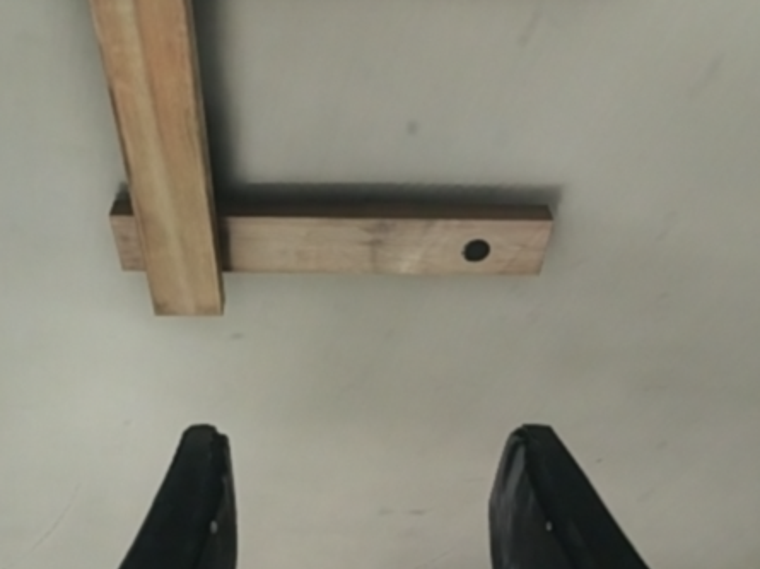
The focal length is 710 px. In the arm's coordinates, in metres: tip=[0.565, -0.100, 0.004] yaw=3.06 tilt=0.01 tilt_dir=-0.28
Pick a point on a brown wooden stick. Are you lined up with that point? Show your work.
Brown wooden stick: at (134, 48)
Spot straight below the gripper: (350, 153)
Offset right in the picture ≈ -0.044 m
Offset up in the picture ≈ 0.030 m
Picture right, in the arm's axes = (cos(yaw), sin(yaw)) = (cos(3.06), sin(3.06)) = (-0.997, 0.082)
Picture up, in the arm's axes = (-sin(yaw), cos(yaw)) = (-0.082, -0.997)
Move = offset right × picture right + offset up × picture up = -0.044 × (-0.997, 0.082) + 0.030 × (-0.082, -0.997) = (0.041, -0.034) m
New position = tip + move = (0.565, -0.100) + (0.041, -0.034) = (0.606, -0.134) m
Distance to move = √(0.041² + (-0.034)²) = 0.053 m
Lined up (within 0.02 m)? 0.053 ≥ 0.02, so no
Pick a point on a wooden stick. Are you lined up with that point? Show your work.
Wooden stick: at (431, 240)
Spot straight below the gripper: (350, 153)
Offset right in the picture ≈ 0.021 m
Offset up in the picture ≈ -0.020 m
Picture right, in the arm's axes = (cos(yaw), sin(yaw)) = (cos(3.06), sin(3.06)) = (-0.997, 0.082)
Picture up, in the arm's axes = (-sin(yaw), cos(yaw)) = (-0.082, -0.997)
Move = offset right × picture right + offset up × picture up = 0.021 × (-0.997, 0.082) + (-0.020) × (-0.082, -0.997) = (-0.019, 0.022) m
New position = tip + move = (0.565, -0.100) + (-0.019, 0.022) = (0.546, -0.078) m
Distance to move = √((-0.019)² + 0.022²) = 0.029 m
Lined up (within 0.02 m)? 0.029 ≥ 0.02, so no
